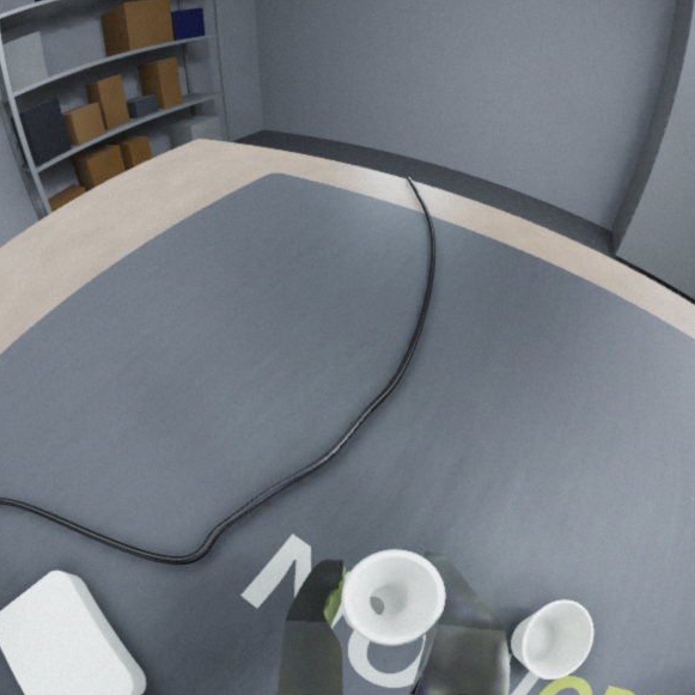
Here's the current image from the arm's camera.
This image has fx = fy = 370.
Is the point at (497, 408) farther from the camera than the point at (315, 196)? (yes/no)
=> no
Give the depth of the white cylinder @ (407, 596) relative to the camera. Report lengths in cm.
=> Somewhere near 6.8 centimetres.
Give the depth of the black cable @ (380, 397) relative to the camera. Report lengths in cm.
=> Close to 20.4 centimetres.
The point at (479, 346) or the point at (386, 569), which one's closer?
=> Pretty sure it's the point at (386, 569).
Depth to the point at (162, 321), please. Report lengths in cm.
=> I'd estimate 24.6 centimetres.
